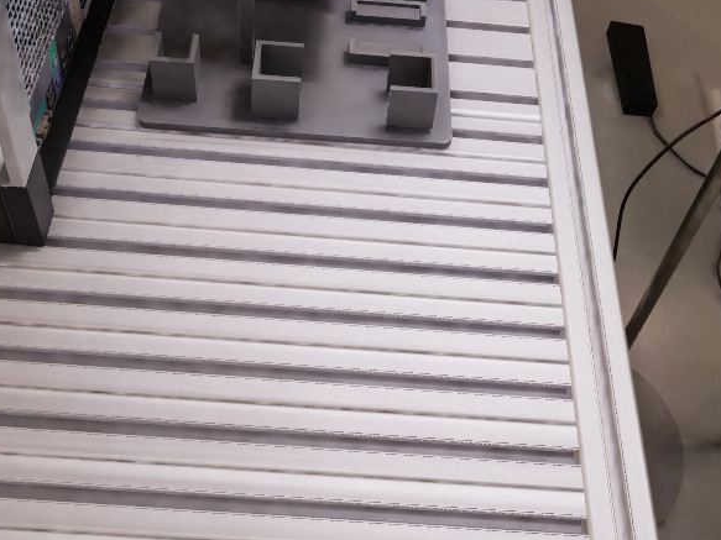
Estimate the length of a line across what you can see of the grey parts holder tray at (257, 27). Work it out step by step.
Actual size ≈ 22.0 cm
Edge pixels: (162, 0), (446, 20)
Apparent size = √((446 − 162)² + (20 − 0)²) = 285 px
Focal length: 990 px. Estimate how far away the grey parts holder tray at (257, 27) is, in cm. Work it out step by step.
Distance = focal length × actual size / apparent size = 990 × 22.0 / 285 = 76.4 cm
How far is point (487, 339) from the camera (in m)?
0.597
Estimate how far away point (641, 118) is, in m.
1.711
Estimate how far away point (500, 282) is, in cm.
62.4
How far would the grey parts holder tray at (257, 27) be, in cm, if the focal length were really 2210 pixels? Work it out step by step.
Distance = focal length × actual size / apparent size = 2210 × 22.0 / 285 = 170.6 cm
